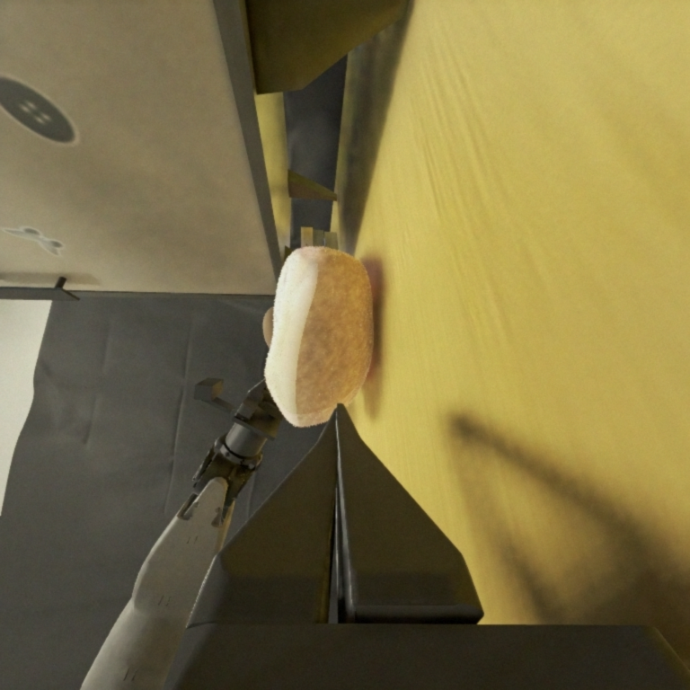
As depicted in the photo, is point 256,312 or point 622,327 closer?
point 622,327

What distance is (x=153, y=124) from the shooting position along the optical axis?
0.199 meters

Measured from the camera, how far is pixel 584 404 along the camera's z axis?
60 millimetres

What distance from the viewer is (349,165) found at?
0.402 m

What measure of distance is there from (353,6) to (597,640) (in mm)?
309

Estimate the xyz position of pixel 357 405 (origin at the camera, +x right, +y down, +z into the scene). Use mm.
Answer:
(19, 94, 354)

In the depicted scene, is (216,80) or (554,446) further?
(216,80)

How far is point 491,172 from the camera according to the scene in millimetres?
90

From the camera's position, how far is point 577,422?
62mm

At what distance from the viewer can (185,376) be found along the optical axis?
110.9 centimetres

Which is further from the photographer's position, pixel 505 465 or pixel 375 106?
pixel 375 106

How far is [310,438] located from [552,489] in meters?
1.113

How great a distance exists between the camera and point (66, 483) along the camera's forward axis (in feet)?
3.067

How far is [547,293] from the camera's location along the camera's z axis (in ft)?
0.227

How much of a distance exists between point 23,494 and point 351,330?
156.3cm

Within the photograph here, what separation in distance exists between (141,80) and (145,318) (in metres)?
1.298

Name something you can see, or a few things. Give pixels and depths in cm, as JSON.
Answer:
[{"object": "peach plush", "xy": [321, 372], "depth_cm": 20.7}]

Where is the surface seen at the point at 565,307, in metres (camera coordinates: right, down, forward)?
(0.062, -0.010, 0.064)
